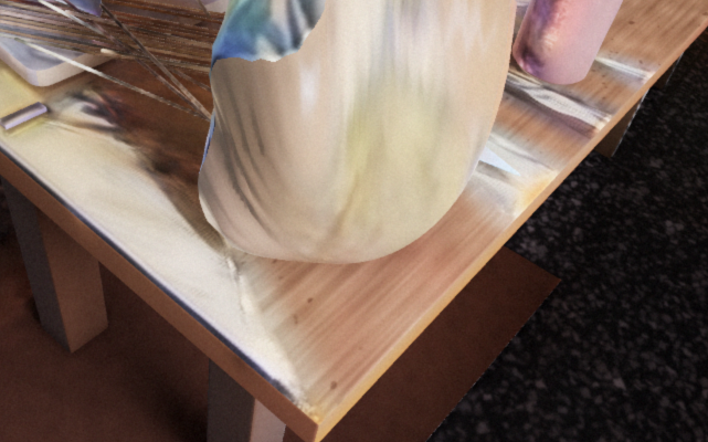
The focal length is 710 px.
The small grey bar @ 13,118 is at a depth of 49.9 cm.
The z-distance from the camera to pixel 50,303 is 78.3 cm.
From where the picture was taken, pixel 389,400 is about 86.4 cm away.
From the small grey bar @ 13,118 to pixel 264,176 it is 22.8 cm.
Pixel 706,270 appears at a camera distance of 112.1 cm.
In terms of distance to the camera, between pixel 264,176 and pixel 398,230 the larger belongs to pixel 398,230.
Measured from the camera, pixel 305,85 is 33.7 cm away.
